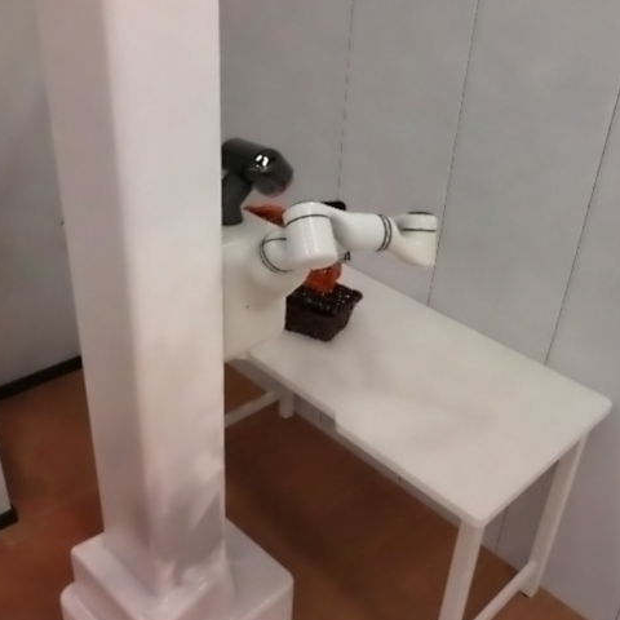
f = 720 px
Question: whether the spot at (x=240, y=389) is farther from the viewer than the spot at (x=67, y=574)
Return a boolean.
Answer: True

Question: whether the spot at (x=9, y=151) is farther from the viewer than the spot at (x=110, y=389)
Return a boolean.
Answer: True

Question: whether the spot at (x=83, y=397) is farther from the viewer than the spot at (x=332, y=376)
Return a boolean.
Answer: True

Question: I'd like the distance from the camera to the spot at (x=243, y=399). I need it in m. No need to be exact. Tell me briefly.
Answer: 2.9 meters, roughly.

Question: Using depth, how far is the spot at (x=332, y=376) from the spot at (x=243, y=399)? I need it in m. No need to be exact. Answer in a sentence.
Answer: They're about 1.2 meters apart.

